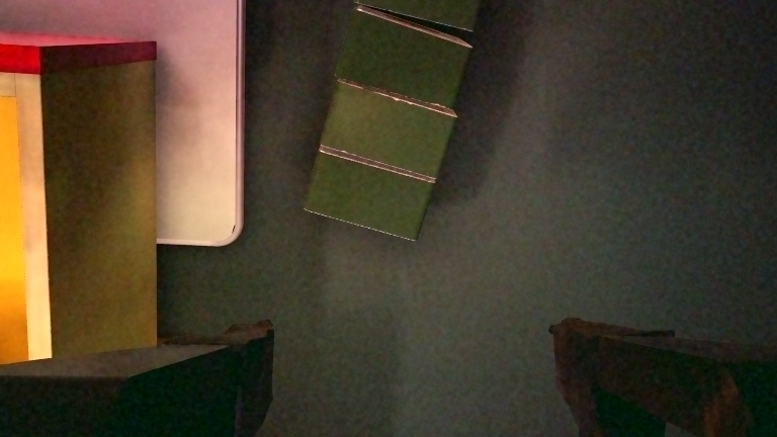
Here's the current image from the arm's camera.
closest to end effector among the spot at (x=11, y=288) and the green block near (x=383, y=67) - the green block near (x=383, y=67)
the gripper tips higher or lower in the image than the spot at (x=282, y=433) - higher
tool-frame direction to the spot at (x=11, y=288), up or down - down
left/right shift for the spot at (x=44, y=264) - 86mm to the left
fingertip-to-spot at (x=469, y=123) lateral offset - 24mm to the right
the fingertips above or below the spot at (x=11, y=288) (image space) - below
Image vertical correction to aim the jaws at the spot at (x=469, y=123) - up
